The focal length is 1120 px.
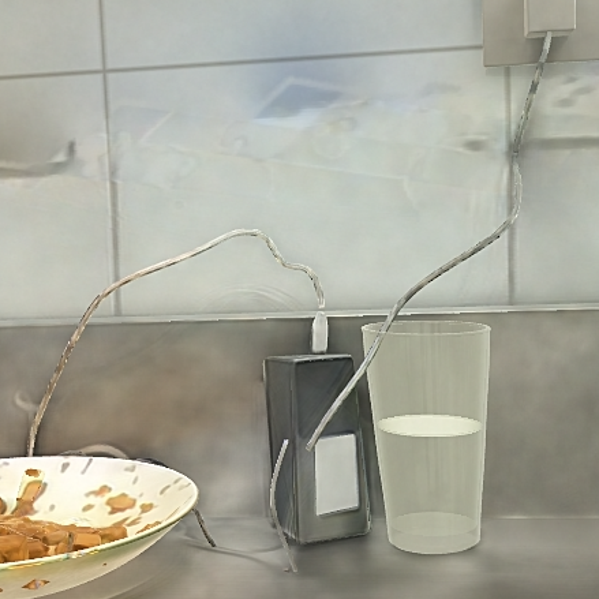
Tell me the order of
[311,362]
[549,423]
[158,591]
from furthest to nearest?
[549,423]
[311,362]
[158,591]

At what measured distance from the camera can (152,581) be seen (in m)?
0.691

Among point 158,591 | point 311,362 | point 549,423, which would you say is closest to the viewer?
point 158,591

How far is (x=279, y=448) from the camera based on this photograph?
2.515 ft

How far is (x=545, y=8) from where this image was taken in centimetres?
77.2

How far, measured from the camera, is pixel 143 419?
83.0 cm

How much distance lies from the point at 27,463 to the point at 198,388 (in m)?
0.142

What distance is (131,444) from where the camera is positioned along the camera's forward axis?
833 millimetres

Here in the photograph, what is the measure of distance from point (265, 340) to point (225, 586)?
7.85 inches

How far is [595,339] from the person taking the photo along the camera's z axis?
788mm

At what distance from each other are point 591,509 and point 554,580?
0.137 m

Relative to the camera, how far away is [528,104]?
777mm

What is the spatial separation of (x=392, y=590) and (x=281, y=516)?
0.427 feet

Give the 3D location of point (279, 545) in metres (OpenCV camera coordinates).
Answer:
(-0.014, 0.168, 0.758)

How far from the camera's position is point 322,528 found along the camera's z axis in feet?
2.488

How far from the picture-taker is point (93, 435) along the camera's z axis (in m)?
0.836

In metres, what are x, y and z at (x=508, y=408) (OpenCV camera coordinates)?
(0.148, 0.078, 0.798)

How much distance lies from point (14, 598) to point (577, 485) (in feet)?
1.311

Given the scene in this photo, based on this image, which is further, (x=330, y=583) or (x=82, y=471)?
(x=82, y=471)

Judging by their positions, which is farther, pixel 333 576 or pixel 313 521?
pixel 313 521

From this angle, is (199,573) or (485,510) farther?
(485,510)

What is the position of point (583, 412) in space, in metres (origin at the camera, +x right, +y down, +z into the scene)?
(0.199, 0.080, 0.793)

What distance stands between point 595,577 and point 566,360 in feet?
0.558
